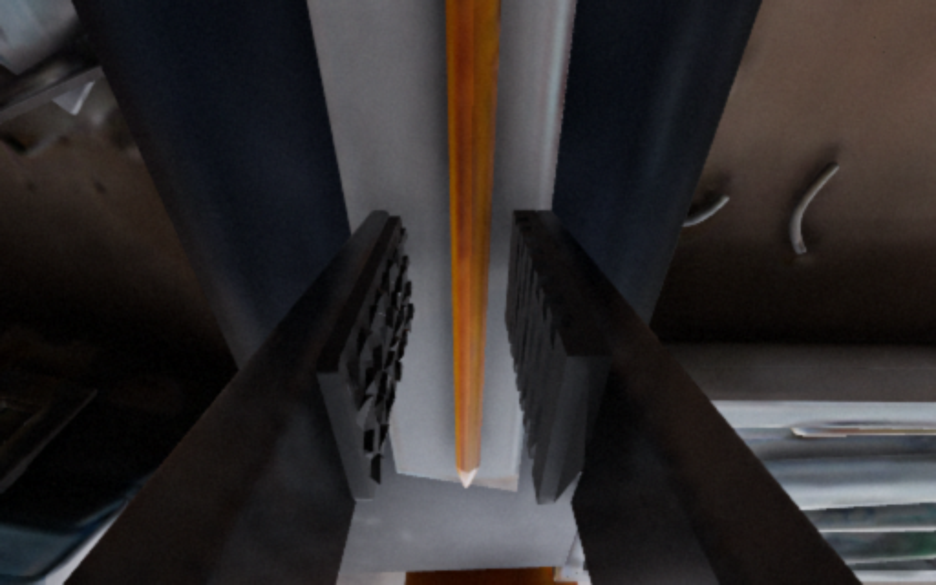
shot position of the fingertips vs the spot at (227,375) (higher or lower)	Higher
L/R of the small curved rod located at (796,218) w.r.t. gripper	Right
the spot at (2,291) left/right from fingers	Left: 174 millimeters
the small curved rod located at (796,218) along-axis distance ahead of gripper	49 millimeters
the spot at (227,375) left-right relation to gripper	Left
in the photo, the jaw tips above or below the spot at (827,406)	Above
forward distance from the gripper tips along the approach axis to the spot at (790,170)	53 millimeters
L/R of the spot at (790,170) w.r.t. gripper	Right
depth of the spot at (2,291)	134 millimeters
